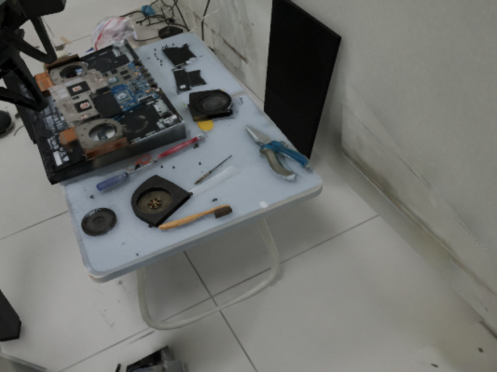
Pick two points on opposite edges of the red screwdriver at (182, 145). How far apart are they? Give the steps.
Physical span ~ 11.6 cm
Opposite edges: (148, 162), (204, 135)
Span in pixels = sqrt((204 - 148)**2 + (162 - 135)**2) = 62 px
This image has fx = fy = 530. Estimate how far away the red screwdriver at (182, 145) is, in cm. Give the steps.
Depth = focal length * physical span / span in pixels = 530 * 11.6 / 62 = 99.2 cm
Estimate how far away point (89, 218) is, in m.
0.882
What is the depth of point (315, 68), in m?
1.094
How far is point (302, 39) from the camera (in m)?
1.113
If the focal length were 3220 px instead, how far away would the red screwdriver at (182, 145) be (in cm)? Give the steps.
Depth = focal length * physical span / span in pixels = 3220 * 11.6 / 62 = 602.5 cm
